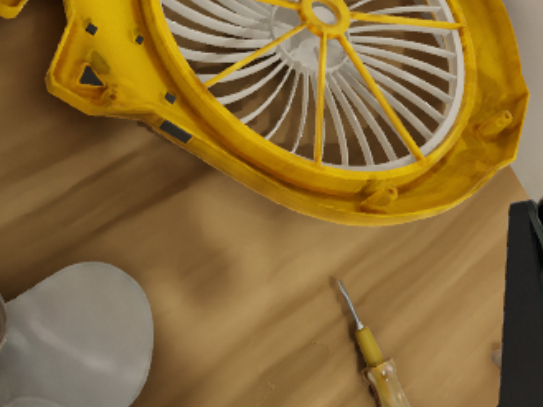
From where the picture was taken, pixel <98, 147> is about 0.48m away.
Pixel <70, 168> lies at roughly 0.47m from the camera.
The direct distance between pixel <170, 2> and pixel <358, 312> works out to 0.18m.
